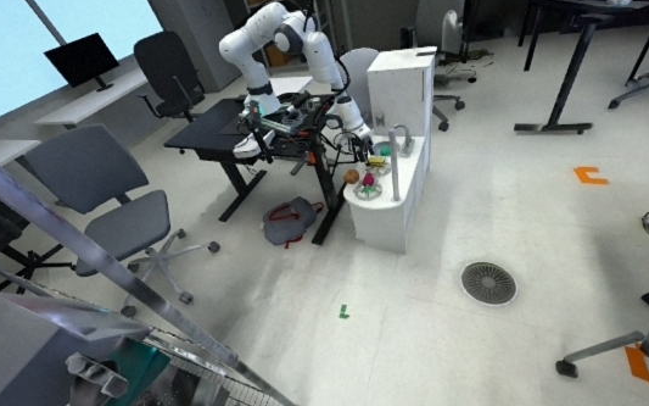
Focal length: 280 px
<question>Need depth of the office chair at 68,159 from the camera.
A. 4.9 ft
B. 9.8 ft</question>
<answer>A</answer>
<question>Need depth of the backpack at 296,220 from the camera.
A. 6.1 ft
B. 2.9 ft
C. 1.4 ft</question>
<answer>A</answer>
<question>Need depth of the point at 492,276 from the camera.
A. 2.5 ft
B. 4.5 ft
C. 8.2 ft
D. 14.7 ft</question>
<answer>B</answer>
<question>Need depth of the point at 363,109 from the camera.
A. 5.9 ft
B. 15.8 ft
C. 9.7 ft</question>
<answer>A</answer>
<question>Need depth of the point at 70,173 from the camera.
A. 4.9 ft
B. 10.5 ft</question>
<answer>A</answer>
<question>Need depth of the point at 456,39 from the camera.
A. 6.6 ft
B. 12.9 ft</question>
<answer>A</answer>
<question>Of the point at 325,227 and the point at 257,73, which is a longer way from the camera?
A. the point at 257,73
B. the point at 325,227</question>
<answer>B</answer>
<question>Quick check: how far is the point at 456,39 from the office chair at 68,159?
A. 4.0 ft
B. 17.8 ft
C. 1.9 ft
D. 8.5 ft</question>
<answer>D</answer>
